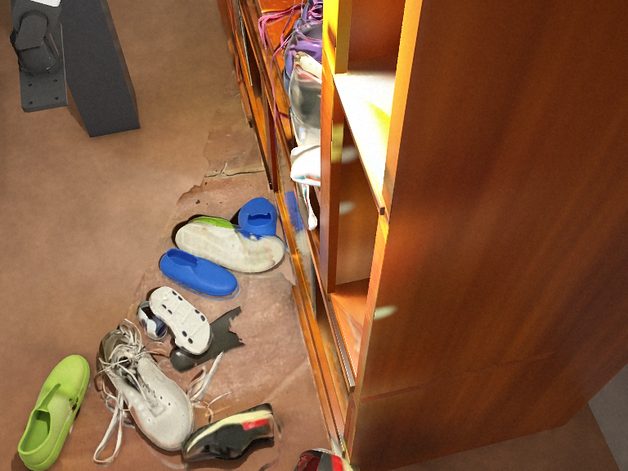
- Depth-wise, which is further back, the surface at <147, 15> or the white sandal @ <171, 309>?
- Farther: the surface at <147, 15>
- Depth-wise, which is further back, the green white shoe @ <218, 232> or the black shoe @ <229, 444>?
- Farther: the green white shoe
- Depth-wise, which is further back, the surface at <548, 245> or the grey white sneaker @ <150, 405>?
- Farther: the grey white sneaker @ <150, 405>
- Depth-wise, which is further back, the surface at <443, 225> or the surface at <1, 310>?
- Farther: the surface at <1, 310>
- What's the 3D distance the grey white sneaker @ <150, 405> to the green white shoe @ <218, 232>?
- They're about 0.43 m apart.
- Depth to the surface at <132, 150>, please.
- Maybe 1.88 m.
